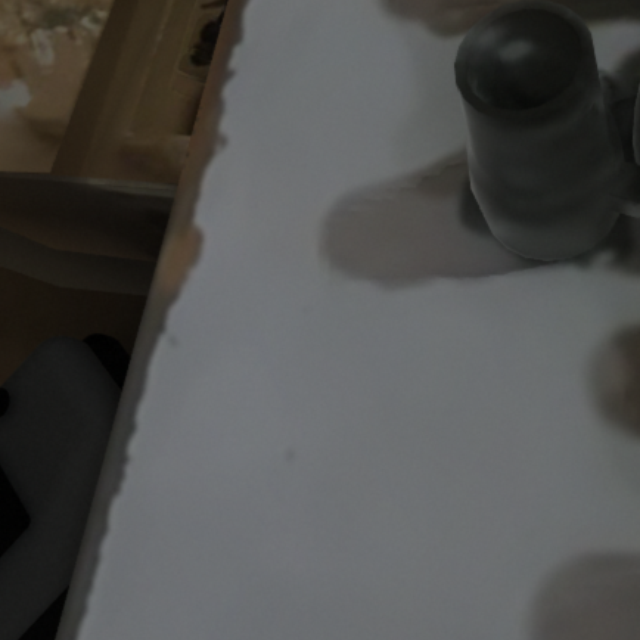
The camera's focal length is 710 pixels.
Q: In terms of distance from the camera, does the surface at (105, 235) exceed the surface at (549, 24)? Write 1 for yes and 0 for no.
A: 1
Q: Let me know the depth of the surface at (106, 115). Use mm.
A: It's 738 mm away.
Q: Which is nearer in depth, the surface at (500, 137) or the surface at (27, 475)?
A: The surface at (500, 137) is closer.
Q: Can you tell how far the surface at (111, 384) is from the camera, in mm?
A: 930 mm from the camera.
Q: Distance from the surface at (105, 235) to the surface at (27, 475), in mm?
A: Close to 425 mm.
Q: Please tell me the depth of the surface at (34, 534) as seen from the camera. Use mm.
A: About 872 mm from the camera.
